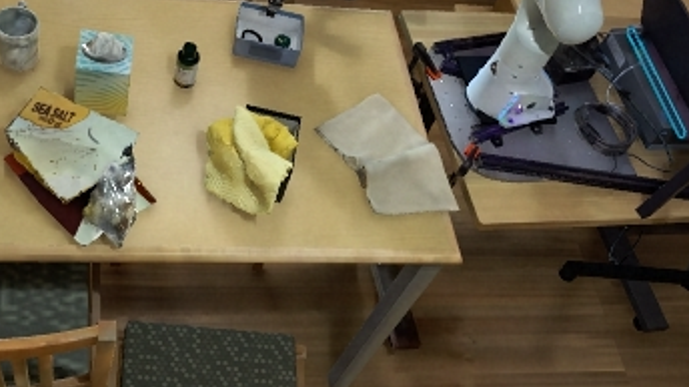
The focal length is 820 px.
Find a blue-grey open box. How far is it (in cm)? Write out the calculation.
Position in the image: (265, 49)
Edge pixels: (236, 27), (302, 42)
Apparent size = √((302 - 236)² + (42 - 27)²) = 68 px
Actual size ≈ 16.2 cm
Depth = focal length × actual size / apparent size = 820 × 16.2 / 68 = 195.4 cm
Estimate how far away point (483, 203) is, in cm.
188.0
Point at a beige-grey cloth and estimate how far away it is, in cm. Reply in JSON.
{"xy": [391, 143], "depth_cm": 186.7}
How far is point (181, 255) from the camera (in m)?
1.62
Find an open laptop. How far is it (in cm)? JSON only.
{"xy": [669, 43], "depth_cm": 196.9}
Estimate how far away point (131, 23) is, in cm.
193.3
